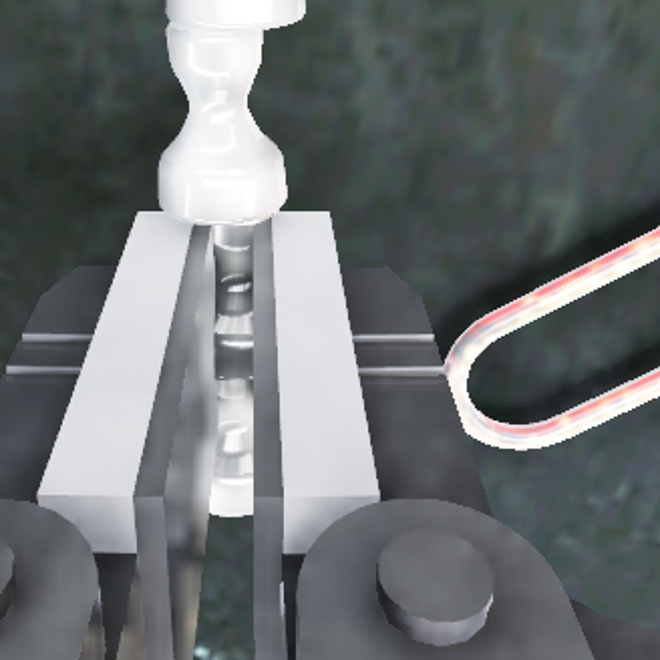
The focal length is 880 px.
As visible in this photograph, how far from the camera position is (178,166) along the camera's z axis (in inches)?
2.73

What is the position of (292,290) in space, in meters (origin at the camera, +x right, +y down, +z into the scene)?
(-0.003, -0.003, 0.065)

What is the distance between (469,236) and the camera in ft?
0.488

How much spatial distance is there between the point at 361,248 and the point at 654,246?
46mm

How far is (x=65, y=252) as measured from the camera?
0.145m

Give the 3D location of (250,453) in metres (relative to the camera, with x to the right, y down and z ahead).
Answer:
(-0.008, 0.011, 0.087)

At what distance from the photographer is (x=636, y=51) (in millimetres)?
133

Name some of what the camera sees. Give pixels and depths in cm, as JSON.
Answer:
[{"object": "bulging rod", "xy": [238, 172], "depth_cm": 6.9}]

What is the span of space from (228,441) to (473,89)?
75 millimetres

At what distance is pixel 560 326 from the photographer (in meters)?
0.160

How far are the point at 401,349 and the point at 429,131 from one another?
3.12 inches

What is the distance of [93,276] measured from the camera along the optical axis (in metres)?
0.073

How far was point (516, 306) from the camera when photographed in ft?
0.485

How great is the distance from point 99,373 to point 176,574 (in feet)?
0.042

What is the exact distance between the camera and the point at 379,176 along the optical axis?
5.56 inches
